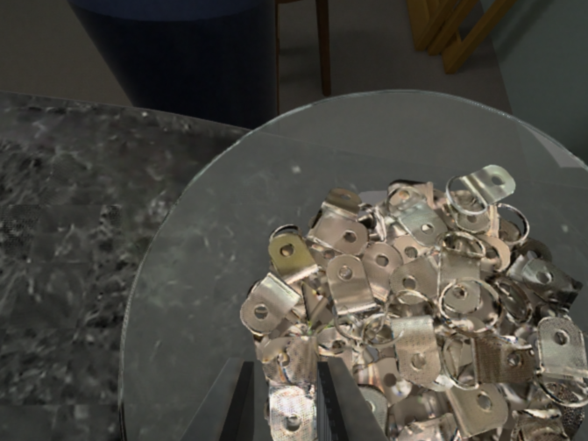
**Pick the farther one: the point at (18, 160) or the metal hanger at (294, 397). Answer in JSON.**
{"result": "point at (18, 160)"}

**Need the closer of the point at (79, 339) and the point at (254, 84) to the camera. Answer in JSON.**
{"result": "point at (79, 339)"}

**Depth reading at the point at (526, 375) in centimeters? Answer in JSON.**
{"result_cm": 10.8}

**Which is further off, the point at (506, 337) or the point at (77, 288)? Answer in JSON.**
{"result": "point at (77, 288)"}

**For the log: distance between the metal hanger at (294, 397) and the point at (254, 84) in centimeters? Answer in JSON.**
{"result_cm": 30.7}

